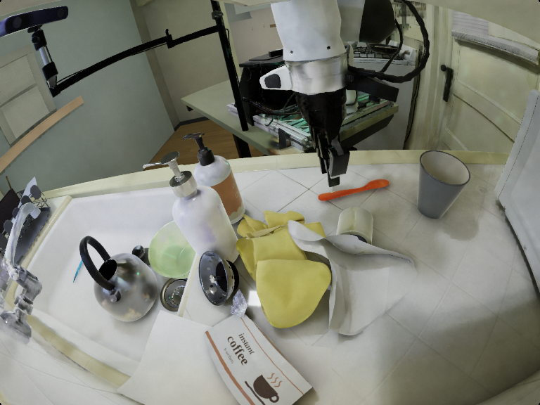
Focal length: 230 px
**Question:** Can you tell how far the gray mug at column 446, row 173 is from the camera? Answer in a sentence.
**Answer:** It's 347 millimetres away.

**Question:** please estimate depth for the flat instant coffee carton at column 249, row 351
Answer in a sentence.
**Answer:** The camera is 246 millimetres from the flat instant coffee carton at column 249, row 351.

**Question:** Tell me the distance from the viewpoint to the yellow rubber gloves at column 285, row 268. Answer in a sentence.
**Answer:** The camera is 294 millimetres from the yellow rubber gloves at column 285, row 268.

**Question:** In this image, which is closer: the silver kettle at column 138, row 283 or the spot at column 247, row 242? Answer in a sentence.
**Answer:** The nearer one is the spot at column 247, row 242.

**Question:** Could you figure out which of the orange spoon at column 325, row 195 and the paper towel at column 380, row 275 is farther away? Tell me briefly.
**Answer:** Looks like the orange spoon.

